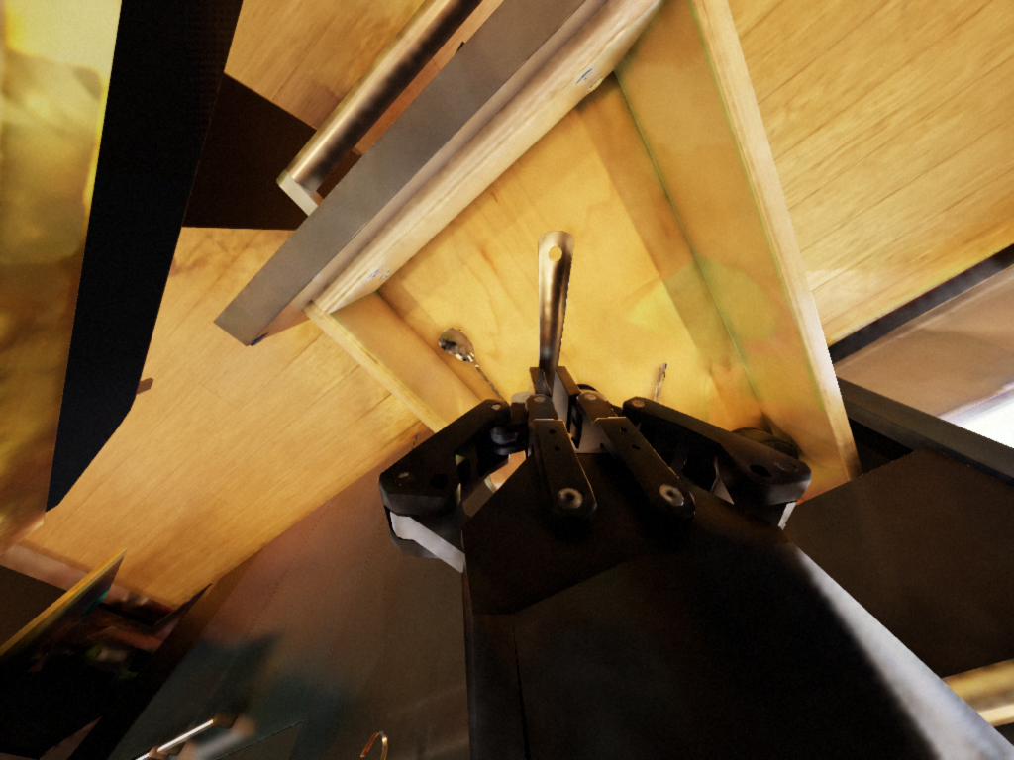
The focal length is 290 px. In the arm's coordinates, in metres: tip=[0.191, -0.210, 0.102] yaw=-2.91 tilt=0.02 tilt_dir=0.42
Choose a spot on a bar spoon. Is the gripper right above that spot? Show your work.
Bar spoon: pixel (464, 346)
Going straight down, the gripper lands at: (525, 324)
Error right in the picture: about -0.058 m
Error up in the picture: about -0.022 m
Picture right, in the arm's axes = (cos(yaw), sin(yaw)) = (cos(-2.91), sin(-2.91)) = (-0.973, -0.230)
Picture up, in the arm's axes = (-sin(yaw), cos(yaw)) = (0.230, -0.973)
Move = error right * picture right + error up * picture up = -0.058 * (-0.973, -0.230) + (-0.022) * (0.230, -0.973) = (0.051, 0.035) m
Goal = tip + move = (0.191, -0.210) + (0.051, 0.035) = (0.242, -0.175) m
Distance to move = sqrt(0.051^2 + 0.035^2) = 0.062 m
Lined up (within 0.02 m)? 0.062 >= 0.02, so no
